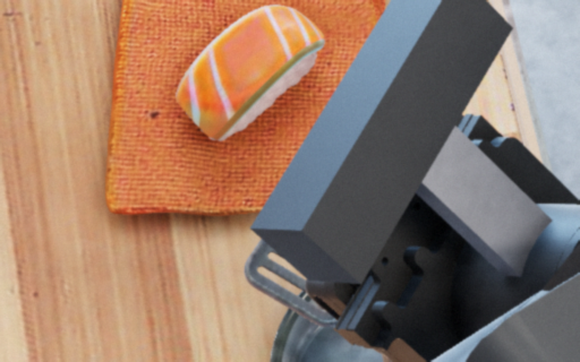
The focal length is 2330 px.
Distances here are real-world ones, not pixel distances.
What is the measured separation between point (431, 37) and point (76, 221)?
27.8 centimetres

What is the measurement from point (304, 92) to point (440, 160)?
258 mm

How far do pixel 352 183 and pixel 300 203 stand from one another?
15 millimetres

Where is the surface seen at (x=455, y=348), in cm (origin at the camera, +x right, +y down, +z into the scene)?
(4.3, 4.3, 60.2)

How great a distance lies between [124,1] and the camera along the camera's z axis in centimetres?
92.4

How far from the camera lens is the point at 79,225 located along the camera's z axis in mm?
894

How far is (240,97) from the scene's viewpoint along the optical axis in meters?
0.876

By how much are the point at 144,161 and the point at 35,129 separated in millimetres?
47

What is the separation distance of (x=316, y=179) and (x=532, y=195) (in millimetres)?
101

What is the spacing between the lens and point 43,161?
0.905 m

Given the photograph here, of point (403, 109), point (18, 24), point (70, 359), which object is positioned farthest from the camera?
point (18, 24)

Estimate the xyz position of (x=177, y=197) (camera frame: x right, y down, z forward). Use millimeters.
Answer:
(-43, 6, 890)

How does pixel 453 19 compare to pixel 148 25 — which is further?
pixel 148 25

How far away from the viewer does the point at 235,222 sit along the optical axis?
89.4 cm

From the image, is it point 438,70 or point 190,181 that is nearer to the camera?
point 438,70

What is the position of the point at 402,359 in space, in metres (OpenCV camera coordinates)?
(0.034, 0.054, 0.709)

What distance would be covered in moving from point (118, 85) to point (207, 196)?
0.195 ft

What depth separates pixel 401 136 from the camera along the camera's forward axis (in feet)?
2.117

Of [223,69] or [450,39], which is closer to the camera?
[450,39]

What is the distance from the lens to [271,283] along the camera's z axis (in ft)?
2.631

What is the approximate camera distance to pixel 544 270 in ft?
2.177

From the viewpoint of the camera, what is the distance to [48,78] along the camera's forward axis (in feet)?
3.015

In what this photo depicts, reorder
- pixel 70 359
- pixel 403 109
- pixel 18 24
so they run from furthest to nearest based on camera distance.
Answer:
pixel 18 24 → pixel 70 359 → pixel 403 109
